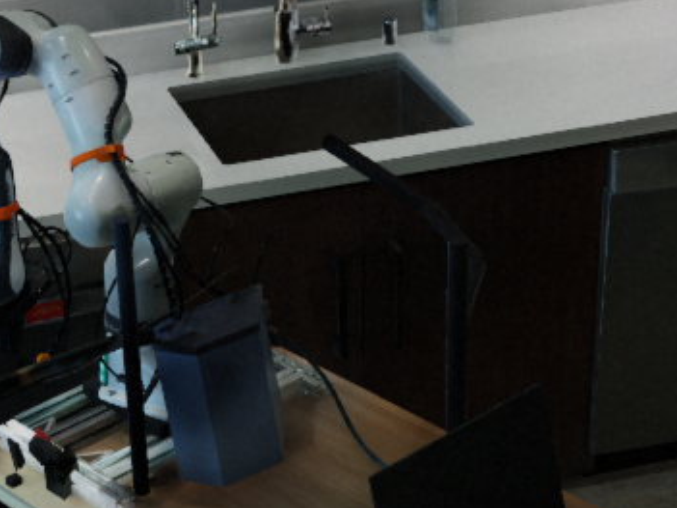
Point (340,101) and the dishwasher door at (672,344): distance in metres?
~0.86 meters
What's the distance to the dishwasher door at (672,344) from the camera position in metres?
~4.77 meters
Could you check if point (531,165) is closer to the camera than 2.9 meters? Answer yes or no.
No
Estimate the camera's range to point (14,111). Answer in metres.
~4.60 meters
How far back from the lens is point (340,101) in metres?
~4.85 meters
Farther one, point (336,124) or point (216,385)?
Point (336,124)
